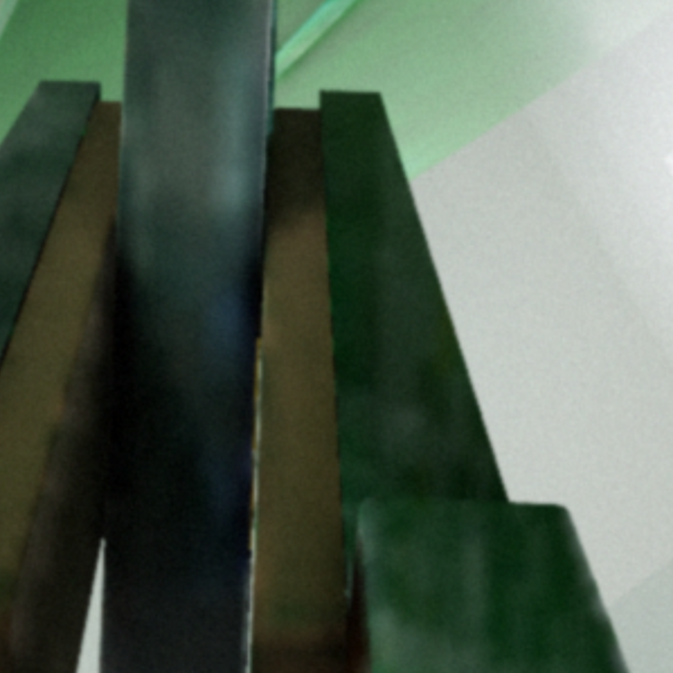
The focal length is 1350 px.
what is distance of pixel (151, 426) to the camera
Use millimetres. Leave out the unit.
67
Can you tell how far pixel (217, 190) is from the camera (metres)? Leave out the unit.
0.066
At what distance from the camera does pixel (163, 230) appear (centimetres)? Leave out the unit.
6.6
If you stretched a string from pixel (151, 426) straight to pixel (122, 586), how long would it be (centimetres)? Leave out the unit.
0.8
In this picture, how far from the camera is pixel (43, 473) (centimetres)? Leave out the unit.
4.9
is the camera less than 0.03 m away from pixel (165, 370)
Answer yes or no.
No
